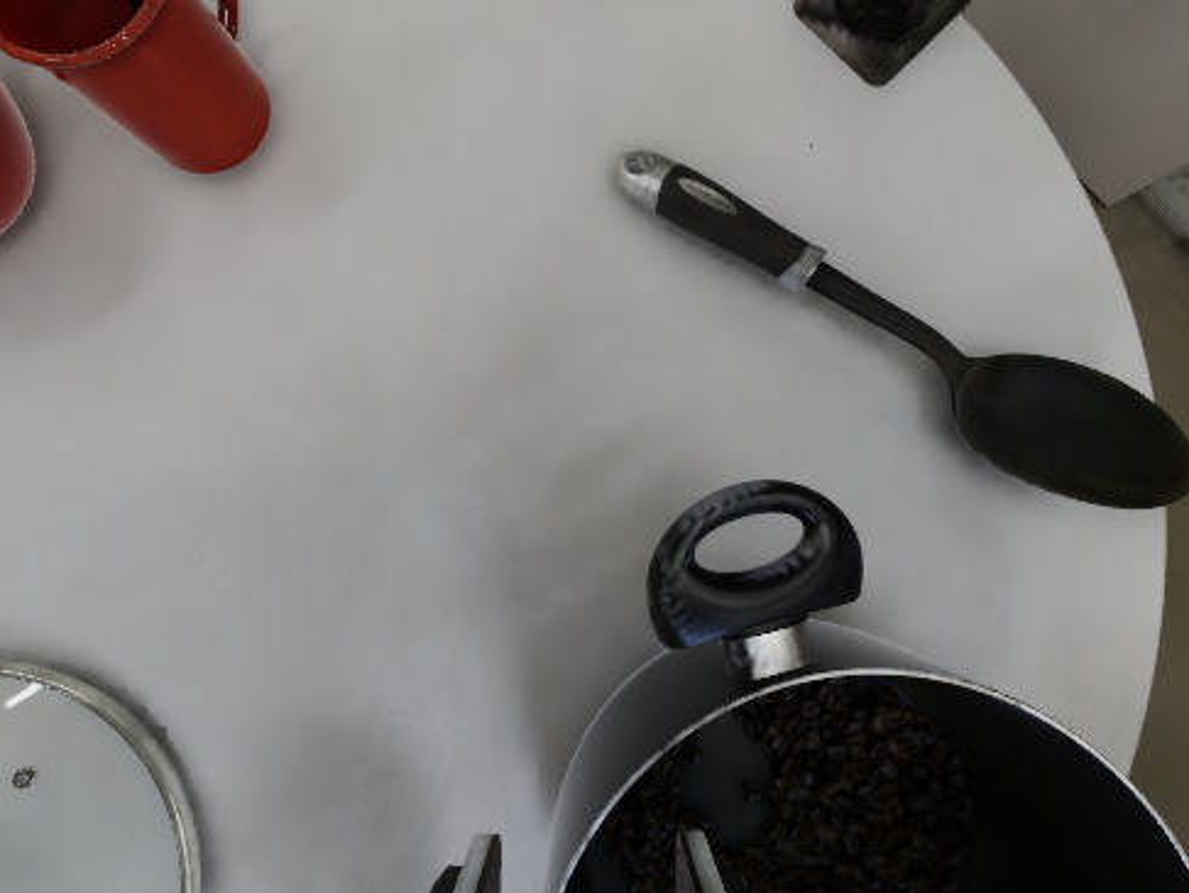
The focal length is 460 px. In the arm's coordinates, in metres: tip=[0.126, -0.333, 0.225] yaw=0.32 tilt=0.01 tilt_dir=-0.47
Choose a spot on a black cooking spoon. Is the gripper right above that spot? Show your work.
Black cooking spoon: pixel (1114, 448)
Where the gripper would land: (586, 658)
Gap right in the picture ≈ 0.287 m
Gap up in the picture ≈ 0.119 m
Picture right, in the arm's axes = (cos(yaw), sin(yaw)) = (cos(0.32), sin(0.32)) = (0.949, 0.315)
Picture up, in the arm's axes = (-sin(yaw), cos(yaw)) = (-0.315, 0.949)
Move = gap right × picture right + gap up × picture up = 0.287 × (0.949, 0.315) + 0.119 × (-0.315, 0.949) = (0.235, 0.203) m
New position = tip + move = (0.126, -0.333) + (0.235, 0.203) = (0.361, -0.130) m
Distance to move = √(0.235² + 0.203²) = 0.311 m
Lined up (within 0.02 m)? 0.311 ≥ 0.02, so no
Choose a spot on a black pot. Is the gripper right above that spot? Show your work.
Black pot: pixel (1058, 825)
Where the gripper would land: (586, 658)
Gap right in the picture ≈ 0.216 m
Gap up in the picture ≈ -0.058 m
Picture right, in the arm's axes = (cos(yaw), sin(yaw)) = (cos(0.32), sin(0.32)) = (0.949, 0.315)
Picture up, in the arm's axes = (-sin(yaw), cos(yaw)) = (-0.315, 0.949)
Move = gap right × picture right + gap up × picture up = 0.216 × (0.949, 0.315) + (-0.058) × (-0.315, 0.949) = (0.223, 0.013) m
New position = tip + move = (0.126, -0.333) + (0.223, 0.013) = (0.349, -0.320) m
Distance to move = √(0.223² + 0.013²) = 0.223 m
Lined up (within 0.02 m)? 0.223 ≥ 0.02, so no
